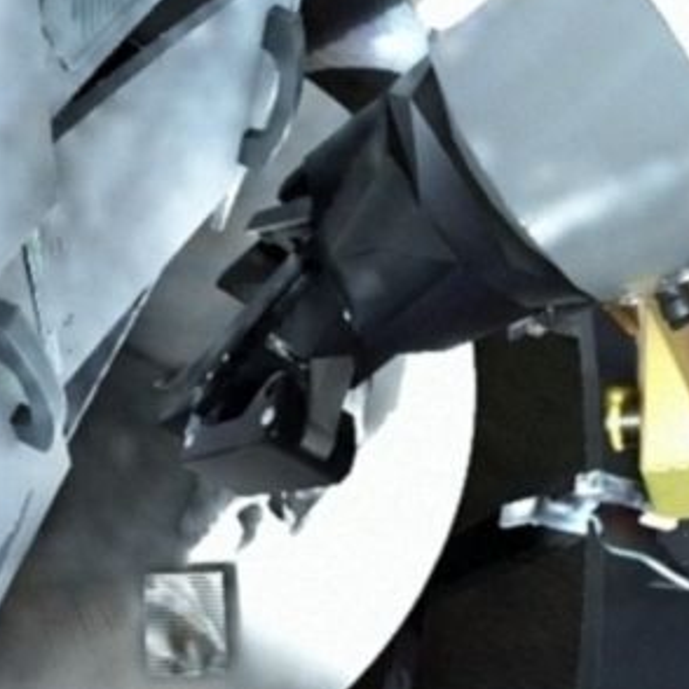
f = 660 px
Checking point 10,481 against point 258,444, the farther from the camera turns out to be point 10,481.
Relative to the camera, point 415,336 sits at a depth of 17.4 centimeters.
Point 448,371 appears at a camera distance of 65.8 centimeters.
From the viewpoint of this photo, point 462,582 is 99.6 centimeters away.
